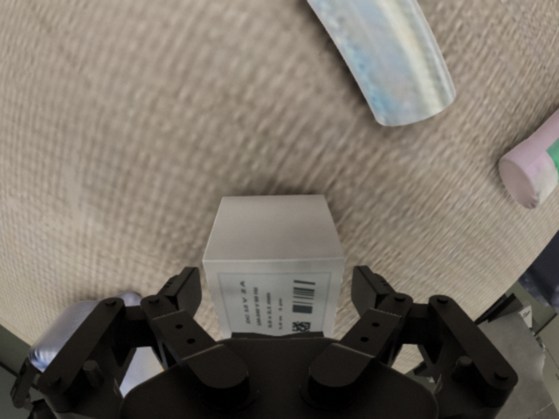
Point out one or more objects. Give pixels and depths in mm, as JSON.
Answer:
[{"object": "clear tube", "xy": [407, 94], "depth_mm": 93}]

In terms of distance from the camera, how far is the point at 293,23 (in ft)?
0.37

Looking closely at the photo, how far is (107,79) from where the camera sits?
0.393 feet

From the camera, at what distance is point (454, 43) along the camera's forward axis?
112 millimetres

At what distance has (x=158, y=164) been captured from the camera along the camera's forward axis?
147mm

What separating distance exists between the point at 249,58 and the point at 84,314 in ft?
0.75

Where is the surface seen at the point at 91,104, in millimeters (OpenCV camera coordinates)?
(-111, -62, 126)

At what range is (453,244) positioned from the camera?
0.606 ft

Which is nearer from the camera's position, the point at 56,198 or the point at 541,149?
the point at 541,149

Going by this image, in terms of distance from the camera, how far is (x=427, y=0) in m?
0.10

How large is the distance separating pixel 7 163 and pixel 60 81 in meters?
0.10

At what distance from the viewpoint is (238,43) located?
0.382ft

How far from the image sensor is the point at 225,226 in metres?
0.13

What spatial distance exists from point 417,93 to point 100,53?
0.527 feet

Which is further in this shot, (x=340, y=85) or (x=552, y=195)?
(x=552, y=195)

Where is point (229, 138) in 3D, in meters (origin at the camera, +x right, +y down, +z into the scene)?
(-0.027, -0.038, 0.142)

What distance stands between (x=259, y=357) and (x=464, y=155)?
0.17 metres

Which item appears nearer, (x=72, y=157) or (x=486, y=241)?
(x=72, y=157)
